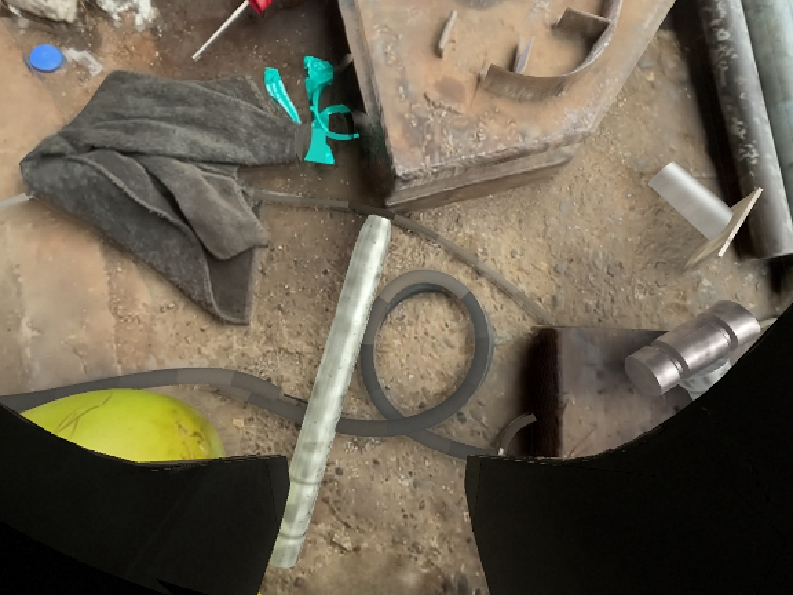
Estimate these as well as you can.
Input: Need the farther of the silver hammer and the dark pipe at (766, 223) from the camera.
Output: The dark pipe
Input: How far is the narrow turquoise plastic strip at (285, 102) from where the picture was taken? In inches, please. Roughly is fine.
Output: 16 inches
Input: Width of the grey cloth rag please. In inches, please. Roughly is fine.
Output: 8 inches
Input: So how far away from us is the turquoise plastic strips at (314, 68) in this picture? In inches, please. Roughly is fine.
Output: 16 inches
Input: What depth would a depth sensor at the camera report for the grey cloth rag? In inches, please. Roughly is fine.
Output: 15 inches
